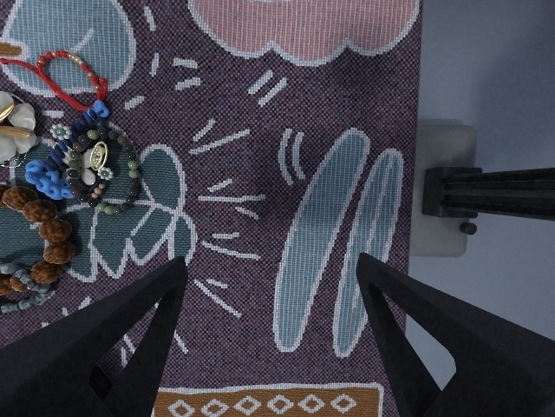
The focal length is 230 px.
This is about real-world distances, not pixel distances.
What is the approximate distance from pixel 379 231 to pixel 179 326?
21.5 centimetres

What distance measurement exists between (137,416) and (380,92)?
0.861 ft

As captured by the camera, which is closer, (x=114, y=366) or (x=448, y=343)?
(x=448, y=343)

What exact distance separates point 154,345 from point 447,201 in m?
0.80

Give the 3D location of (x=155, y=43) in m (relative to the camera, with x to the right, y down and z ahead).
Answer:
(-0.107, -0.145, 0.199)

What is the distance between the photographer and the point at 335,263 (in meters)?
0.22

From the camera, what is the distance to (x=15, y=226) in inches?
8.25

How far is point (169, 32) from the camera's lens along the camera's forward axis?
19.5cm

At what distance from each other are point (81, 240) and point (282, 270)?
7.49 inches

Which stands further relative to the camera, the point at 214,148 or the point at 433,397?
the point at 214,148

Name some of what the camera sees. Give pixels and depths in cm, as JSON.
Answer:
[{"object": "grey blue bead bracelet", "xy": [32, 301], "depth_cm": 20.8}, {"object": "blue twisted cord", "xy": [41, 177], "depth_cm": 18.8}, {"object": "red cord bracelet", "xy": [81, 62], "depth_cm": 19.4}, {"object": "brown bead bracelet", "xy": [55, 253], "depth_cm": 19.3}, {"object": "charm strand", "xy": [97, 163], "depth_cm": 19.1}]

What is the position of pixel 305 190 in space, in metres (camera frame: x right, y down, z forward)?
(0.026, -0.017, 0.213)

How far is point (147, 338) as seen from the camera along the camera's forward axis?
92mm

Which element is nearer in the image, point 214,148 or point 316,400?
point 214,148

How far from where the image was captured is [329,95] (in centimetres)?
20.7

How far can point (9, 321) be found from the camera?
0.711 feet

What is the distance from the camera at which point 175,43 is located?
0.638 feet

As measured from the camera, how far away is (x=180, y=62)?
0.19 meters
